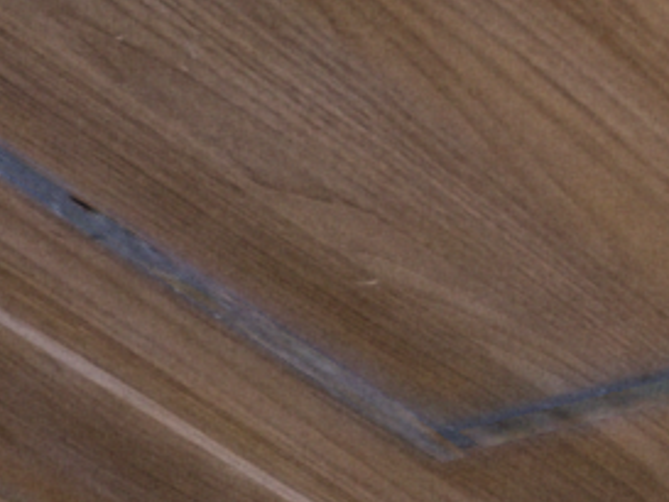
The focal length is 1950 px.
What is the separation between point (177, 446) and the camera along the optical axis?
0.844m

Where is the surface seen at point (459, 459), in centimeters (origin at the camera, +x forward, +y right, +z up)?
(79.2, 5.0, -8.4)

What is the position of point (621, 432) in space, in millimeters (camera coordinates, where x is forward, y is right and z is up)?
(741, 108, -68)

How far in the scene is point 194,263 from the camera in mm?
706

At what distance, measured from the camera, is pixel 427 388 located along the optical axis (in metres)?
0.747

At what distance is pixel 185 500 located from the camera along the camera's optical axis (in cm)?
89.2

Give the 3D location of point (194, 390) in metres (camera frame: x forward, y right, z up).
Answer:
(0.794, -0.057, -0.057)

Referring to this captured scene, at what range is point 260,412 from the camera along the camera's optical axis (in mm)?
797

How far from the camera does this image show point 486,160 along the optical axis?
611mm

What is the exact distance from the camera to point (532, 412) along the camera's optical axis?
0.744 metres

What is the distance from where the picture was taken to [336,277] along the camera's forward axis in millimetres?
692

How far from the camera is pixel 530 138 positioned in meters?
0.595
